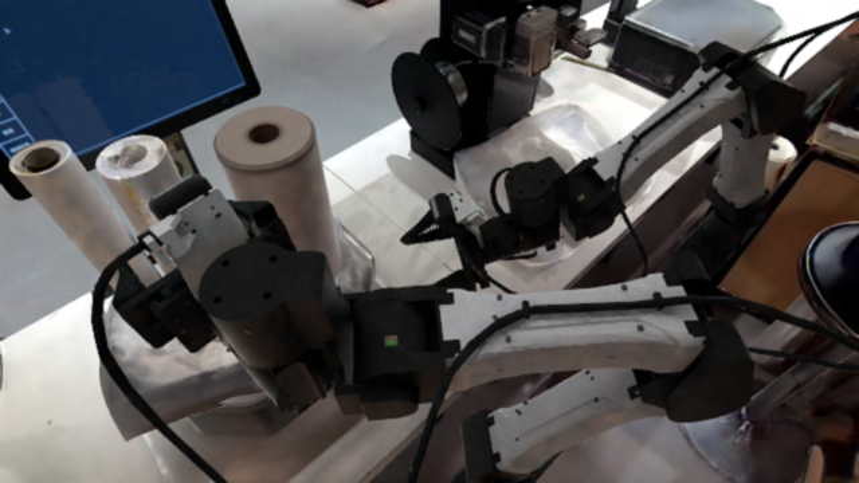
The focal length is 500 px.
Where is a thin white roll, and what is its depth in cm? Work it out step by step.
Location: (61, 185)
Edge pixels: (53, 218), (94, 182)
Apparent span = √((94 - 53)² + (218 - 182)²) = 55 px
Actual span ≈ 5.3 cm
Distance from the camera = focal length × actual span / apparent span = 500 × 5.3 / 55 = 48.2 cm
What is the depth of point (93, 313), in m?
0.327
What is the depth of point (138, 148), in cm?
48.5
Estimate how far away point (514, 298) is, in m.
0.362
